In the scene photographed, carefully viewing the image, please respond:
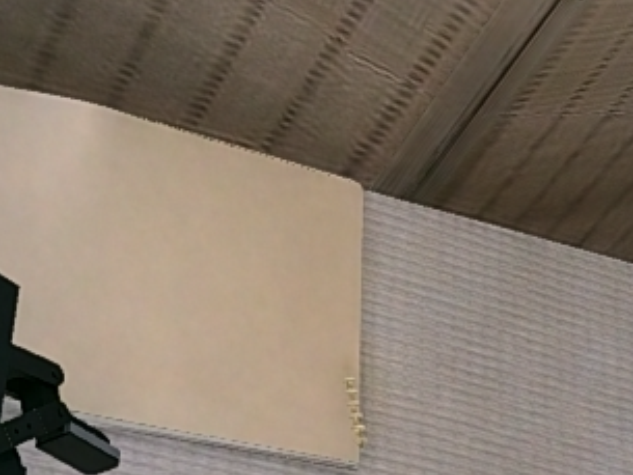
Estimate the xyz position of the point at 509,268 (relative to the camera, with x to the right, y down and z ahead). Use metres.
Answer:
(0.134, 0.022, 1.197)

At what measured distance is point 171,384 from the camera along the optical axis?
1.03m

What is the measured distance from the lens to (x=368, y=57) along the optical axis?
136.7cm

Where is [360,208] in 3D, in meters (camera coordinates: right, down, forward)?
(0.029, -0.019, 1.161)

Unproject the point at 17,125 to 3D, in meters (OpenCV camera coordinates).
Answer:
(-0.184, -0.069, 1.087)

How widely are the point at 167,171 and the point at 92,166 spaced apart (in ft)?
0.16

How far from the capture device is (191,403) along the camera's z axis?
1034 millimetres

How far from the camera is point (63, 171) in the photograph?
1.08m

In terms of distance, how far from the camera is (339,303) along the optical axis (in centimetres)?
111.5

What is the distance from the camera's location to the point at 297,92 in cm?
142.3

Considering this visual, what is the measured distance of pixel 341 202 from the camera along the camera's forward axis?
115.7 cm

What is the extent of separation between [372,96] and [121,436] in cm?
47.1

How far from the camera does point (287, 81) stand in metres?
1.42

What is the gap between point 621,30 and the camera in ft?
4.43

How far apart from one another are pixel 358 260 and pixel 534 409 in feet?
0.50
